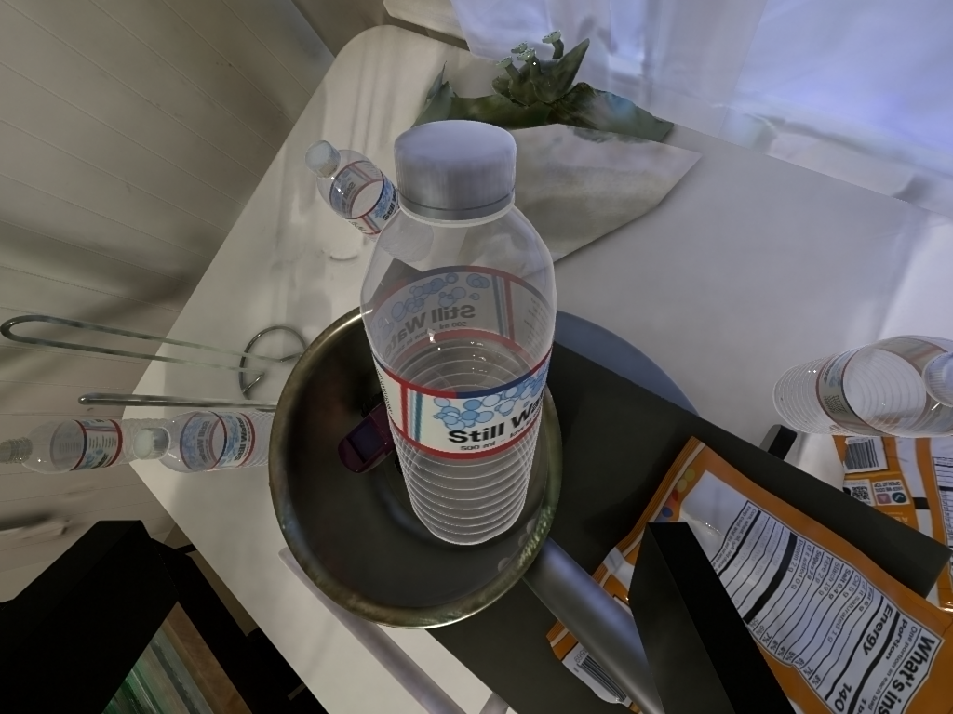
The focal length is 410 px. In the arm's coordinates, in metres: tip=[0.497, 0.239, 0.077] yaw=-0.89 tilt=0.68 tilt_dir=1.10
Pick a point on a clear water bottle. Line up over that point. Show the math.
Clear water bottle: pixel (449, 282)
Going straight down, the gripper lands at: (499, 467)
Offset right in the image ≈ 0.005 m (measured in the arm's xy plane; from this camera angle, the point appears left of the landing spot)
Offset up in the image ≈ 0.051 m
Image right, in the arm's axes = (cos(yaw), sin(yaw)) = (cos(-0.89), sin(-0.89)) = (0.629, -0.777)
Image up, in the arm's axes = (-sin(yaw), cos(yaw)) = (0.777, 0.629)
Move = offset right × image right + offset up × image up = 0.005 × (0.629, -0.777) + 0.051 × (0.777, 0.629) = (0.043, 0.028) m
Goal = tip + move = (0.497, 0.239) + (0.043, 0.028) = (0.540, 0.267) m
Distance to move = √(0.043² + 0.028²) = 0.051 m
Lined up already (within 0.02 m)? 0.051 ≥ 0.02, so no
